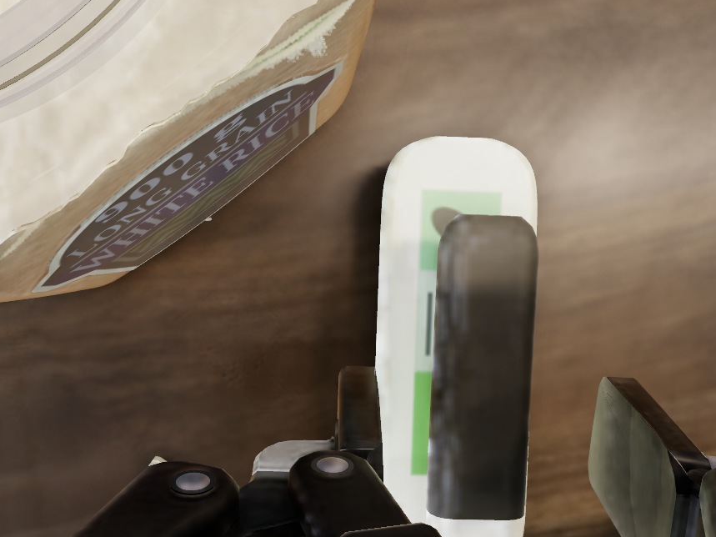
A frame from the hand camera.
Am I right that point 297,533 is closer to the camera than point 522,501, or not?
Answer:
yes
Would you say point 54,353 sits under 50 centimetres away from the camera?
Answer:
yes
Which lies at a shorter distance from the camera: point 423,177 or point 20,284?
Answer:
point 20,284
How far is point 320,86 from me, looking through this camera? In centimetres, please. Leave out the unit.
Answer:
16
In the actual world, point 297,533 is how far from point 54,353? In centimetres, please. Leave out the unit.
Answer:
13
What is the direct line distance between point 20,284 and point 320,86? In centimetres, please. Leave out the unit.
Answer:
6
does the camera sit more than 6.1 centimetres from point 15,281
Answer:
yes
How long would a straight line from point 522,501 to point 423,177 be? In centimetres, please. Leave out the unit.
Answer:
8
